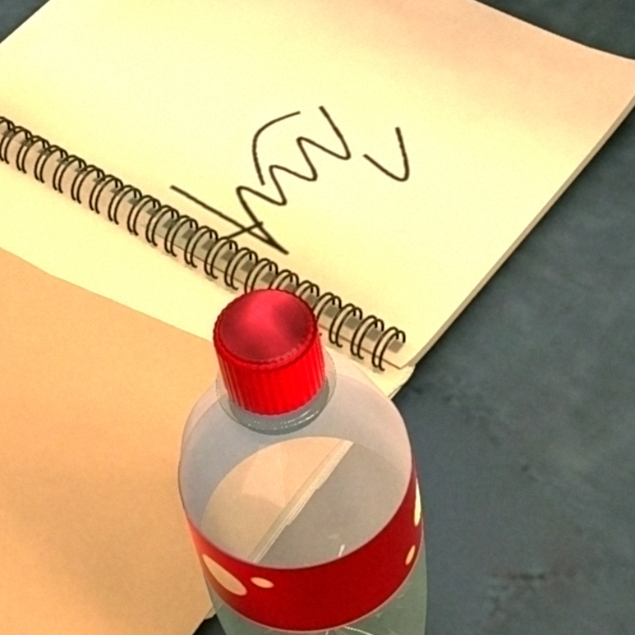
i need the depth for the clear plastic bottle at [290, 514] It's roughly 39.7 centimeters from the lens.
Estimate the camera's range to point [24, 334]. It's roughly 55.6 centimeters from the lens.
Depth of point [595, 300] from the viewer? Roughly 55.5 centimeters from the viewpoint.
From the camera, how far is point [396, 219]? Depth: 57.4 centimeters.
Checking: how far is point [24, 324] from my camera right now? It's about 55.9 centimeters away.
How far away from the viewer does point [53, 167] sit? Somewhere near 60.1 centimeters.
Compute the depth of point [203, 154] in camera coordinates. I'd say 59.9 centimeters.
